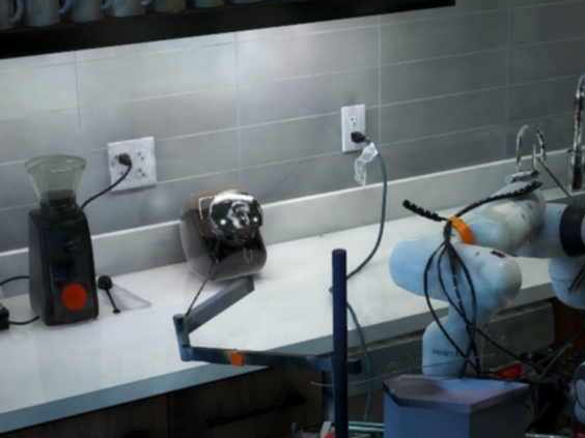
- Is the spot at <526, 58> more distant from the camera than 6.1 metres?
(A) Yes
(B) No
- B
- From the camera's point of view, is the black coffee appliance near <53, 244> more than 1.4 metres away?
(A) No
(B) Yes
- B
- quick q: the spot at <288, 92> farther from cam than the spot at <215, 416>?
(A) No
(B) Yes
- B
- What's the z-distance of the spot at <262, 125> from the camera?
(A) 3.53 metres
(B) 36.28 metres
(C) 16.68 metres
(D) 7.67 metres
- A
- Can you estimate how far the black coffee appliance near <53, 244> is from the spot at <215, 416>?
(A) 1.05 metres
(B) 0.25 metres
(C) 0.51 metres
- C
